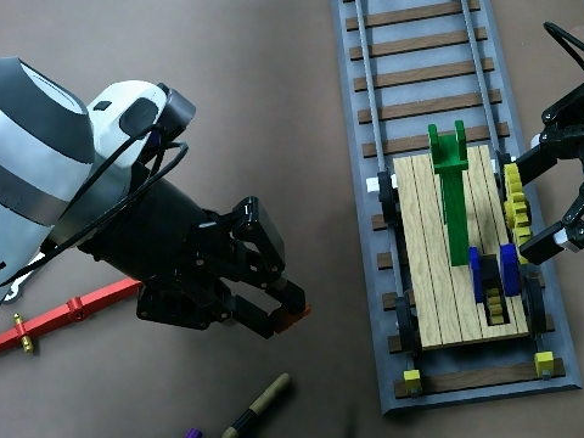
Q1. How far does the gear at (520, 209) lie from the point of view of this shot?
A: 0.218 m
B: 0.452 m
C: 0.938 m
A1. C

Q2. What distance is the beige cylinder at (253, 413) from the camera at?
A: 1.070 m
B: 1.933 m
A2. A

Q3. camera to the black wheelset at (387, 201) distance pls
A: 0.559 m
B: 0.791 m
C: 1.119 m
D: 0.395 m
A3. C

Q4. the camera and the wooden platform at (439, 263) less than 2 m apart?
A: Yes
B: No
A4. A

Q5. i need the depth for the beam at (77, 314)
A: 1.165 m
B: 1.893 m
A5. A

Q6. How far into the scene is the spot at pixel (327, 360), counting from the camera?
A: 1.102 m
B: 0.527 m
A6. A

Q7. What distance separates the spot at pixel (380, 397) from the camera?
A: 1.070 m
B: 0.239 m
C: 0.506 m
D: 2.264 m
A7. A

